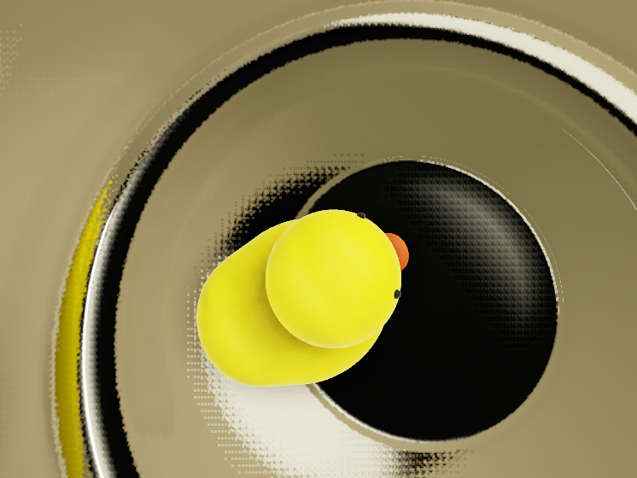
foreground pick, the yellow rubber duck at (283, 302) vs the spot at (623, 56): the yellow rubber duck at (283, 302)
the spot at (609, 285) range from camera: 3.7 inches
measured depth of the spot at (482, 26): 4.3 inches
true distance the yellow rubber duck at (283, 302) to the spot at (623, 56): 5.1 inches
the spot at (492, 193) distance from viewpoint: 4.0 inches
the spot at (609, 117) depth estimate: 4.1 inches
